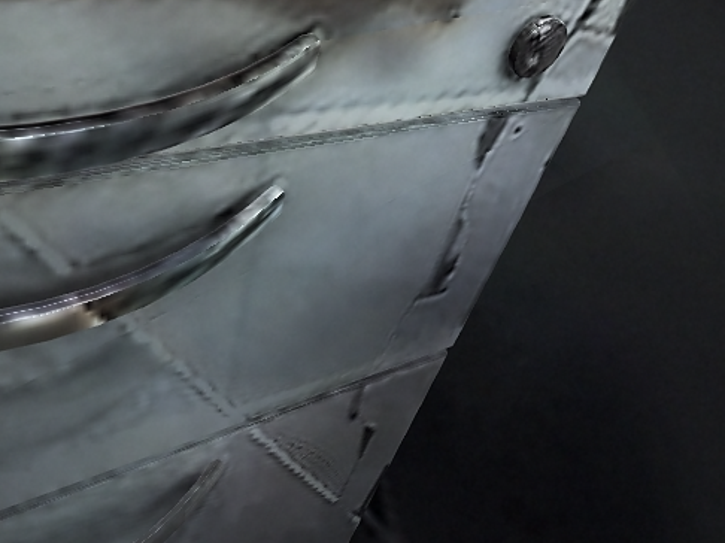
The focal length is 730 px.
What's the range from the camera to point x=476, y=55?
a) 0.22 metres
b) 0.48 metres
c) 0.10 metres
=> a
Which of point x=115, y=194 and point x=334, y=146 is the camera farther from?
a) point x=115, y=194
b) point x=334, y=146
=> b
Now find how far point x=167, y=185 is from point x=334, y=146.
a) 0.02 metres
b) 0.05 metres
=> b
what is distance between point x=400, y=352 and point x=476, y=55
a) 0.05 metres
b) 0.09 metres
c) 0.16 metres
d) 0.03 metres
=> c
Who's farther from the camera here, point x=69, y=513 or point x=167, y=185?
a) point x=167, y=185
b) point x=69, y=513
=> b
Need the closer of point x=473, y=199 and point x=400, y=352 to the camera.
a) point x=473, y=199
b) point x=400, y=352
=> a
